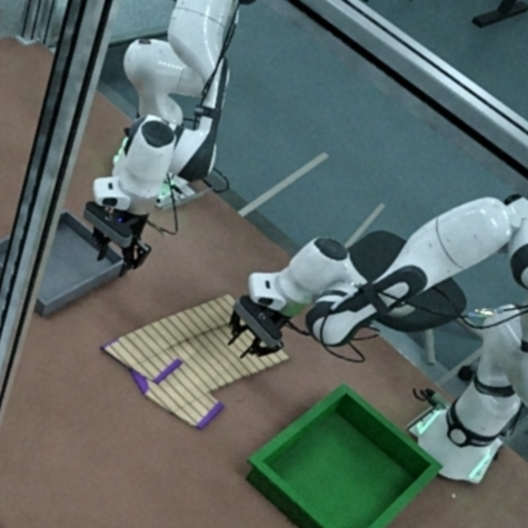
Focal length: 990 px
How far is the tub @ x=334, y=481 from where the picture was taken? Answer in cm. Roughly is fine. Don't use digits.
two hundred fourteen centimetres
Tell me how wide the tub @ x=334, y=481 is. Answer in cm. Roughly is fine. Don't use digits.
twenty-nine centimetres
